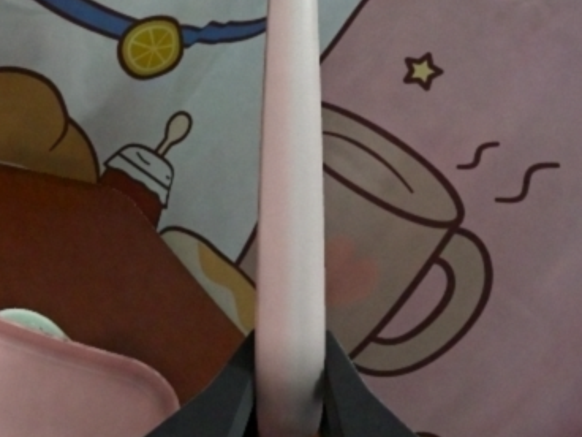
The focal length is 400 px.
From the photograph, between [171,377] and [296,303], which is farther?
[171,377]

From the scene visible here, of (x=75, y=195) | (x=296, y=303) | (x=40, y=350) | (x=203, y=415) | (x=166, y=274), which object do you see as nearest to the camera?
(x=203, y=415)

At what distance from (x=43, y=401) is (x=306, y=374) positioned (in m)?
0.191

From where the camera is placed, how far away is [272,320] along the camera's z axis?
8.0 centimetres

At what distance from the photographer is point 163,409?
0.231 metres

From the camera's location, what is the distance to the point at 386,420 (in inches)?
2.36

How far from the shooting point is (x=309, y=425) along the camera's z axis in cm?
8.4

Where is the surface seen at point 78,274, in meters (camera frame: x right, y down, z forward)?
(-0.214, 0.056, 0.358)

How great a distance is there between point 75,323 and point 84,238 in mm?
152

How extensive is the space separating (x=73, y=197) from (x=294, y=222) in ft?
1.648

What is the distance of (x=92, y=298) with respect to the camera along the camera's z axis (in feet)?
1.120

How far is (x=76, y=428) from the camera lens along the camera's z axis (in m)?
0.180

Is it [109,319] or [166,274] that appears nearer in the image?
[109,319]

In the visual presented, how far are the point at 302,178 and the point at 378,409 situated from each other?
0.052m

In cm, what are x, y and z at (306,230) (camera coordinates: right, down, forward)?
(0.3, 0.3, 8.7)

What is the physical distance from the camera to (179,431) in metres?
0.056

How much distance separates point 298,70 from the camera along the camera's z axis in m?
0.099
